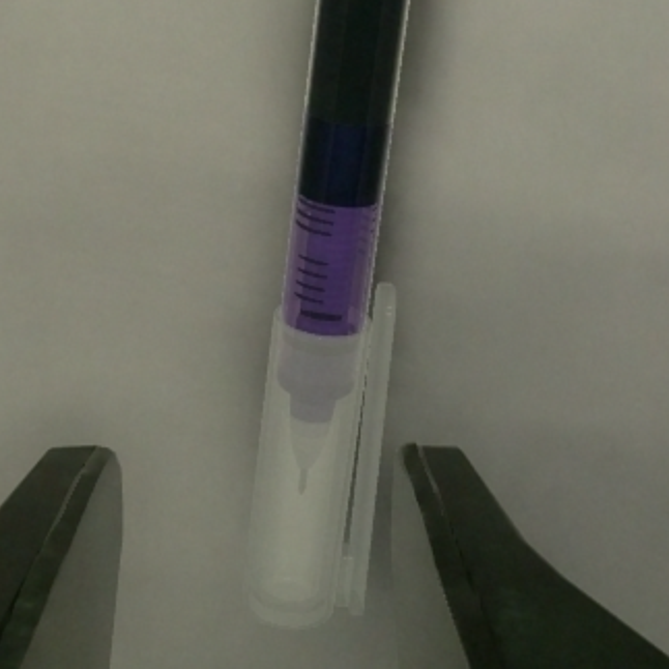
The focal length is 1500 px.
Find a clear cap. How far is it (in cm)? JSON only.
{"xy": [297, 452], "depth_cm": 17.8}
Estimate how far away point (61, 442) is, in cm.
19.1
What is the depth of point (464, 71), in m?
0.176
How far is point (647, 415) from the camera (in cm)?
18.9
